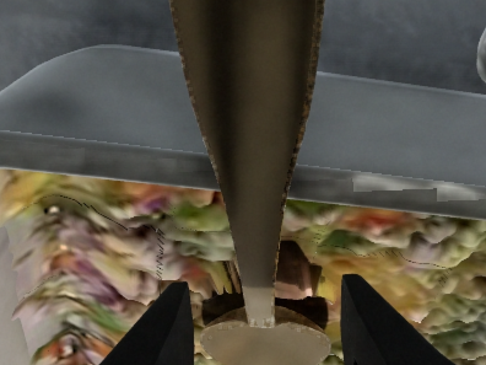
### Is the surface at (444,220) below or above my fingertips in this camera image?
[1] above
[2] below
[1]

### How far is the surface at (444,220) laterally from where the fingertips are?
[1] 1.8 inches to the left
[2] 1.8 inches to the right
[2]

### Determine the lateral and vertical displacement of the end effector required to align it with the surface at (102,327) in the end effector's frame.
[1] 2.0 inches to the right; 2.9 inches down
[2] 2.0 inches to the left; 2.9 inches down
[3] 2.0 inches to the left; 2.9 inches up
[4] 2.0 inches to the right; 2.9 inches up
[2]

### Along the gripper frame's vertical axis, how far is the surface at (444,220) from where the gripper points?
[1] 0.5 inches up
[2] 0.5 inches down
[2]

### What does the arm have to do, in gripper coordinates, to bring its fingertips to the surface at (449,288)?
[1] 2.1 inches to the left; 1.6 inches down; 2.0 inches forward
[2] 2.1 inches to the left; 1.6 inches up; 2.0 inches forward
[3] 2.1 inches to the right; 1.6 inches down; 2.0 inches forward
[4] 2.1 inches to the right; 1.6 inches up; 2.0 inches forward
[3]

